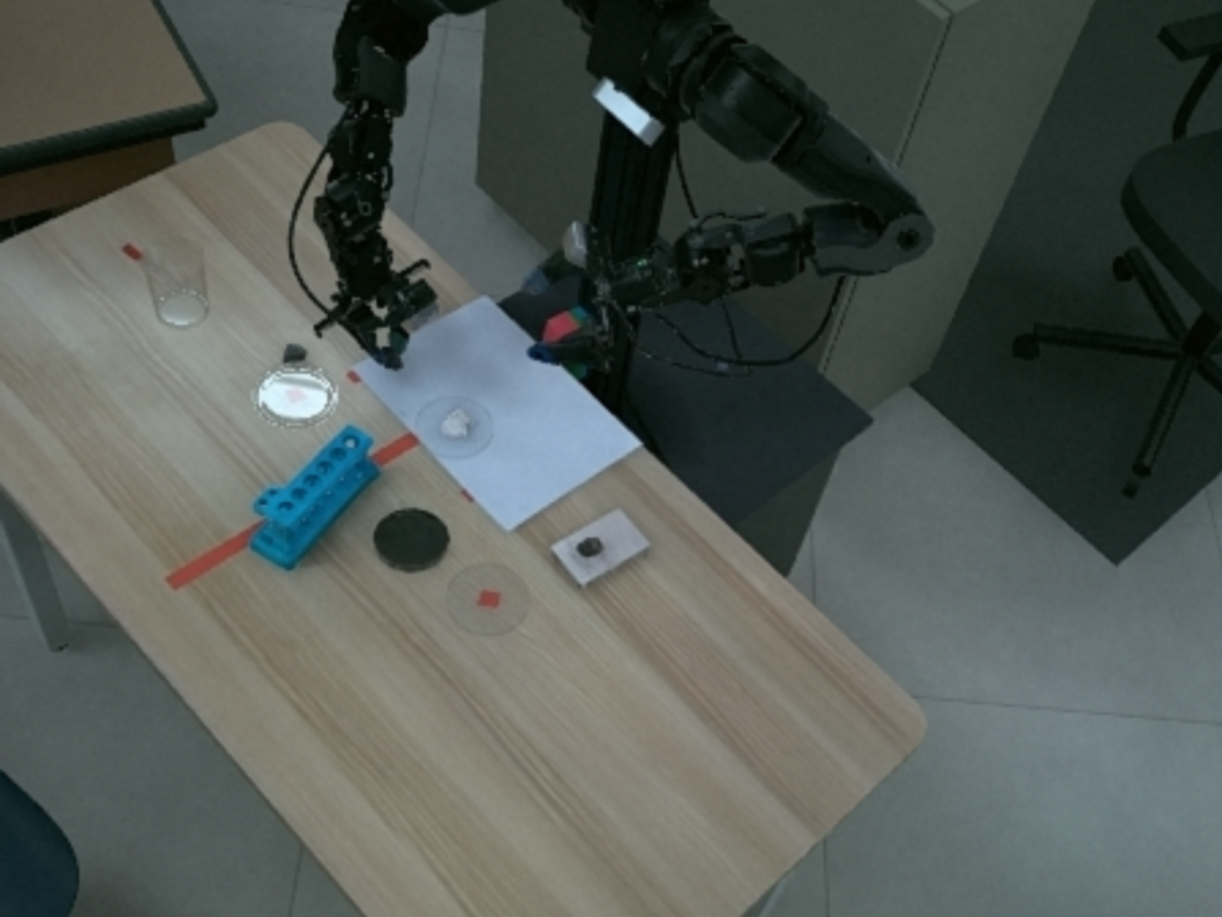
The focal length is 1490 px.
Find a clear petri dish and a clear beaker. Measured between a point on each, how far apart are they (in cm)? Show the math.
Clear petri dish: pixel (489, 607), depth ≈ 163.8 cm
Clear beaker: pixel (173, 252), depth ≈ 177.8 cm
Difference across the image ≈ 57.3 cm
Depth difference = 177.8 - 163.8 = 14.0 cm
Distance = √(difference across the image² + depth difference²) = √(57.3² + 14.0²) = 59.0 cm
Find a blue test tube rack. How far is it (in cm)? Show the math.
Location: (334, 481)
Edges: (257, 553), (367, 436)
Size in pixels = √((367 - 257)² + (553 - 436)²) = 161 px
True size ≈ 17.5 cm
Distance from the camera = focal length × true size / size in pixels = 1490 × 17.5 / 161 = 162.0 cm
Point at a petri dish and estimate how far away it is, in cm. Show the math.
Location: (405, 536)
Edges: (370, 537), (452, 537)
Size in pixels = 452 - 370 = 82 px
True size ≈ 9.0 cm
Distance from the camera = focal length × true size / size in pixels = 1490 × 9.0 / 82 = 163.5 cm
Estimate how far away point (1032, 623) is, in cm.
266.3
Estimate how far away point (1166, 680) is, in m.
2.638
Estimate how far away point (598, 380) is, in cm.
193.3
